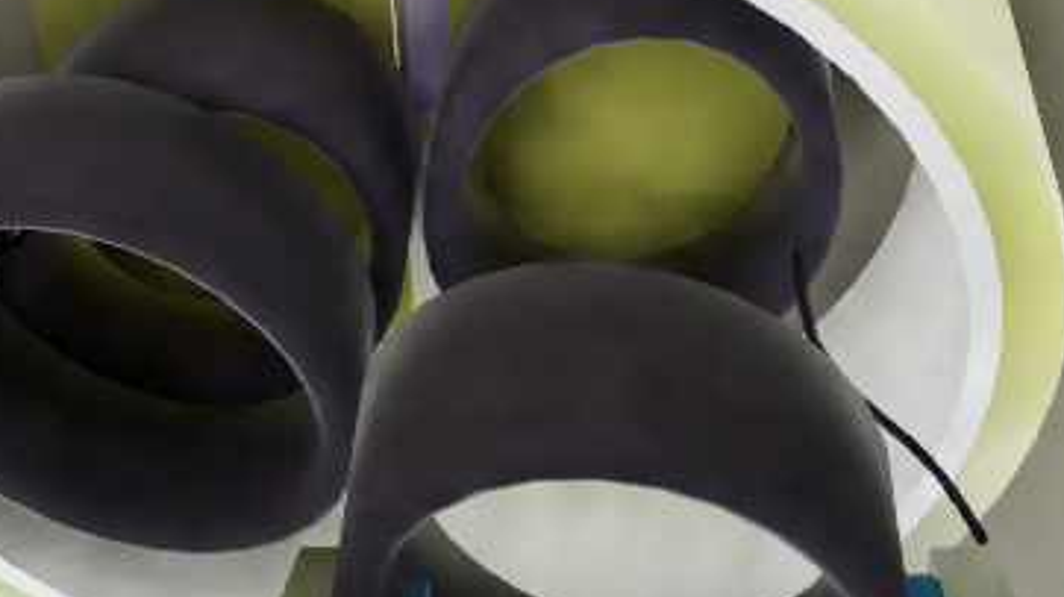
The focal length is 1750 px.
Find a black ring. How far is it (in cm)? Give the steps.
Position in the image: (598, 342)
Edge pixels: (343, 507), (895, 507)
Apparent span = 895 - 343 = 552 px
Actual span ≈ 2.8 cm
Depth = focal length · actual span / apparent span = 1750 · 2.8 / 552 = 8.9 cm
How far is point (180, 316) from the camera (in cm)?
14.1
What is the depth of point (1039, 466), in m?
0.159
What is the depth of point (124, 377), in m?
0.135
